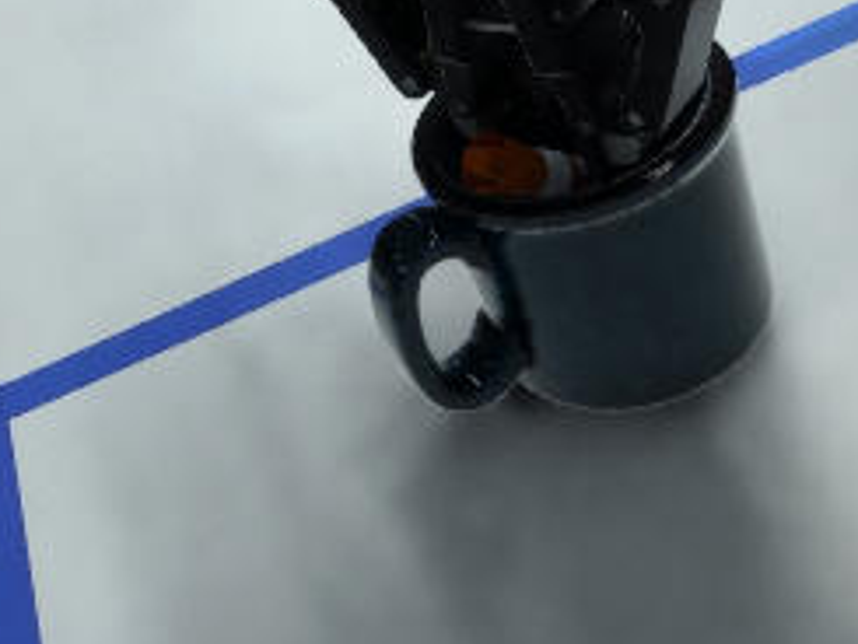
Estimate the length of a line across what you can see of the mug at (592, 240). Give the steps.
True size: about 12.4 cm
Edge pixels: (368, 285), (756, 208)
Apparent size = sqrt((756 - 368)^2 + (285 - 208)^2) = 396 px
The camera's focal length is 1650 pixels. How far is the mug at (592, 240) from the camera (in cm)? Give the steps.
Distance from the camera = focal length * true size / apparent size = 1650 * 12.4 / 396 = 51.7 cm
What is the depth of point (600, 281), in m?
0.504
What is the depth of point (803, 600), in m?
0.461
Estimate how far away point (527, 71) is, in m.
0.565
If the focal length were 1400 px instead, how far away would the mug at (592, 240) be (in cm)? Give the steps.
Distance from the camera = focal length * true size / apparent size = 1400 * 12.4 / 396 = 43.8 cm
